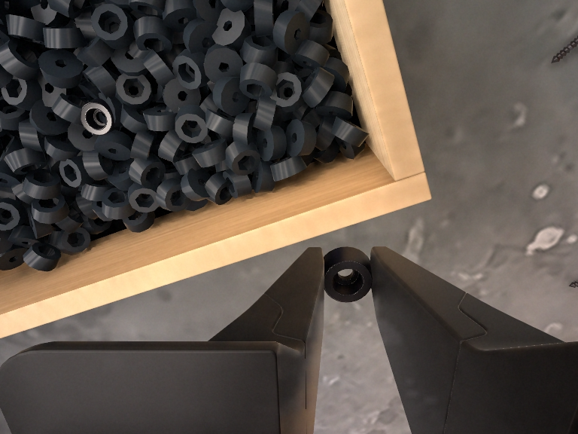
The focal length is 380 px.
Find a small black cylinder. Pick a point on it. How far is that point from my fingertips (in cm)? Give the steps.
Where the fingertips would meet: at (340, 264), depth: about 11.0 cm
Small black cylinder: at (337, 291), depth: about 10.8 cm
Ahead = object depth - fingertip depth = 10.8 - 11.0 = -0.2 cm
Right of the fingertips: about -0.1 cm
Down from the fingertips: about 0.8 cm
Distance = sqrt(ahead^2 + right^2 + down^2) = sqrt((-0.2)^2 + (-0.1)^2 + 0.8^2) = 0.8 cm
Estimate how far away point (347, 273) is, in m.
0.24
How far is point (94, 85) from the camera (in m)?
0.16
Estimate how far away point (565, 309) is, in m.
0.25
